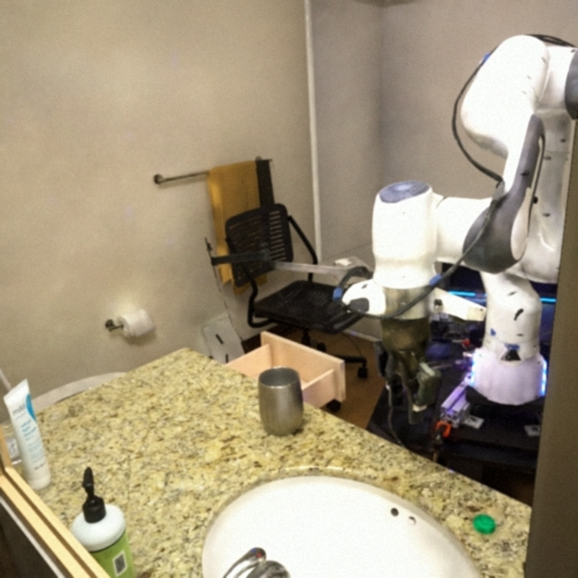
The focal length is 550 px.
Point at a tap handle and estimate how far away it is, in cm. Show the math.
Location: (257, 555)
Opposite edges: (225, 573), (265, 551)
Apparent size = sqrt((265 - 225)**2 + (573 - 551)**2) = 46 px
Physical size ~ 5.1 cm
Depth = focal length * physical size / apparent size = 550 * 5.1 / 46 = 61.0 cm
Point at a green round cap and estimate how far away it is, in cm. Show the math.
Location: (485, 527)
Opposite edges: (473, 524), (495, 524)
Apparent size = 495 - 473 = 22 px
Physical size ~ 3.2 cm
Depth = focal length * physical size / apparent size = 550 * 3.2 / 22 = 80.0 cm
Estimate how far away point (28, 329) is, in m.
2.260
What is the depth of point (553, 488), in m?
0.171
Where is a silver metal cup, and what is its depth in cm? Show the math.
Location: (272, 389)
Opposite edges: (277, 367), (283, 434)
Apparent size = sqrt((283 - 277)**2 + (434 - 367)**2) = 67 px
Physical size ~ 12.7 cm
Depth = focal length * physical size / apparent size = 550 * 12.7 / 67 = 104.3 cm
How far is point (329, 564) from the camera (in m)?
0.915
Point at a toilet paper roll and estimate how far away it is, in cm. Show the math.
Location: (136, 320)
Opposite edges: (133, 312), (140, 335)
Apparent size = sqrt((140 - 133)**2 + (335 - 312)**2) = 24 px
Physical size ~ 11.2 cm
Depth = focal length * physical size / apparent size = 550 * 11.2 / 24 = 256.7 cm
